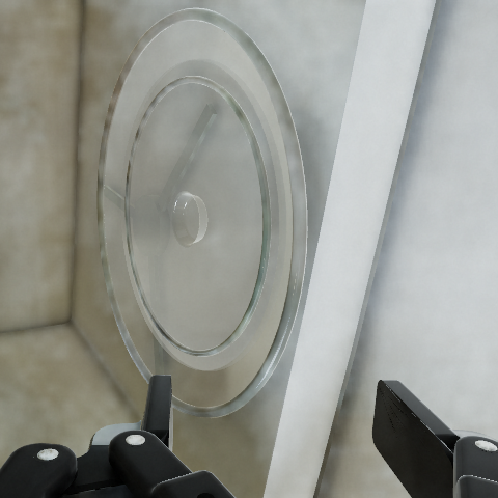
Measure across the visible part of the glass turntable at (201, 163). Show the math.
True span ≈ 22.1 cm
Opposite edges: (201, 8), (201, 418)
Apparent span = 418 - 8 = 410 px
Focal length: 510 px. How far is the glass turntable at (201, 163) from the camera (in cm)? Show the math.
Distance = focal length × true span / apparent span = 510 × 22.1 / 410 = 27.5 cm
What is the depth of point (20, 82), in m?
0.454
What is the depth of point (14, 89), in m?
0.454
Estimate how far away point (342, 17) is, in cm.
20.8
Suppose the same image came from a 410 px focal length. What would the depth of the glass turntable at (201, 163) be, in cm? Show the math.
Distance = focal length × true span / apparent span = 410 × 22.1 / 410 = 22.1 cm
